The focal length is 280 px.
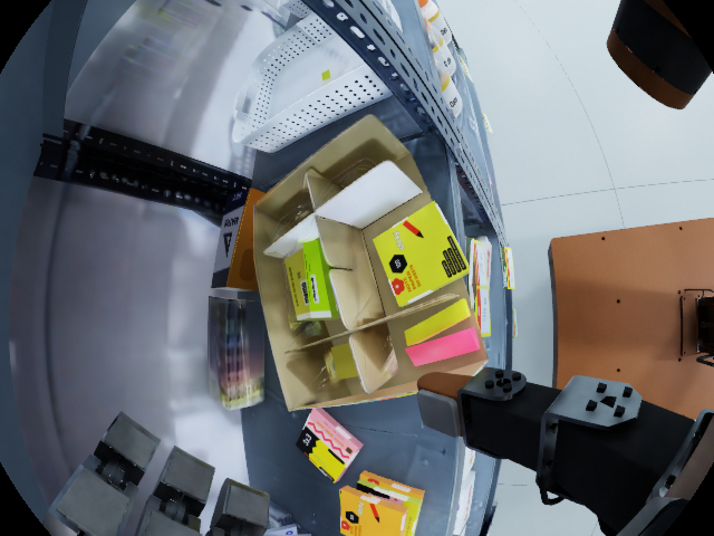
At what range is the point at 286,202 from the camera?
1.080 feet

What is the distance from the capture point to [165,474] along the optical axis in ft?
0.318

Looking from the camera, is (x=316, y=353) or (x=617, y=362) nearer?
(x=316, y=353)

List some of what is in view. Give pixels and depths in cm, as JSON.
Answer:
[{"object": "clear plastic box", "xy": [235, 327], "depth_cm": 36.1}, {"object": "yellow sticky note pack", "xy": [407, 256], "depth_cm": 27.3}, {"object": "white perforated basket", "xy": [319, 61], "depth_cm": 43.5}]

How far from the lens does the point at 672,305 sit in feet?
1.315

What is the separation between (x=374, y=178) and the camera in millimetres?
246

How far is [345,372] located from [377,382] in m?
0.067

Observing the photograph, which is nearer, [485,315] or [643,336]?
[485,315]

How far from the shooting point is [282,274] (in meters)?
0.303

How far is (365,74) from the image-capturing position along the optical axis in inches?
11.09

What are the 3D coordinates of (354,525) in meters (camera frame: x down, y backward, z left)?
(0.296, -0.226, 0.003)

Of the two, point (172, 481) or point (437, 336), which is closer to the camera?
point (172, 481)

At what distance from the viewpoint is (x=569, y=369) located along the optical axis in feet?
1.865

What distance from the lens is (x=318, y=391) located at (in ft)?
0.901

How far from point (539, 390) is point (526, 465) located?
3.1 centimetres

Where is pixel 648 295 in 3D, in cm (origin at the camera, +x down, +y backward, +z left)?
(7.3, -45.4, -78.3)

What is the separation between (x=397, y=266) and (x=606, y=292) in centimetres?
68.1

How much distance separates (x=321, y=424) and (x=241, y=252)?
26.2 cm
